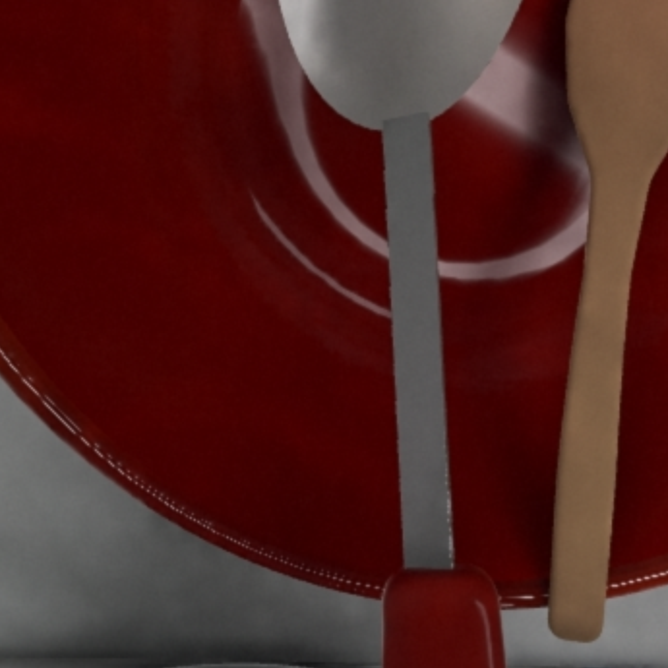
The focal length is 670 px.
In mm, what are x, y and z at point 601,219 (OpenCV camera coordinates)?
(45, -19, 112)

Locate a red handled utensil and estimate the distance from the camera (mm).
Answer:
(380,20), 84 mm

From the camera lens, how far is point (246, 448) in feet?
0.413

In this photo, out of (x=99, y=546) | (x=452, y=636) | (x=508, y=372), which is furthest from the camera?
(x=99, y=546)

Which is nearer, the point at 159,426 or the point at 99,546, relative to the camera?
the point at 159,426

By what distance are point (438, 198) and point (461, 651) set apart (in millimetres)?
94

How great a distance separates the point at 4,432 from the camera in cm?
18.3

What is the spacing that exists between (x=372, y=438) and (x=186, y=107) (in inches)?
2.79

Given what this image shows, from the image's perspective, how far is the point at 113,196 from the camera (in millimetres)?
124

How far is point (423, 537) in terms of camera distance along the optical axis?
7.6cm

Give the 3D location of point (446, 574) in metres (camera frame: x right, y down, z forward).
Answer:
(0.013, 0.027, 0.073)

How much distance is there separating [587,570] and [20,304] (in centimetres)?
10.0

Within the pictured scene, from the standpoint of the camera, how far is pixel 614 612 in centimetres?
18.5

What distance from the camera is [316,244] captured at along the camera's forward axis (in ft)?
0.476

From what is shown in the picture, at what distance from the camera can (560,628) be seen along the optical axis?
0.354 ft

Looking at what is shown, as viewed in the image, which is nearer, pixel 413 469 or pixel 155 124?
pixel 413 469

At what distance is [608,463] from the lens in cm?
10.8

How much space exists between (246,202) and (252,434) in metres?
0.046

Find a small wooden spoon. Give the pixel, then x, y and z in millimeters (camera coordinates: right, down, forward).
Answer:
(649, 20), at (52, -51, 114)
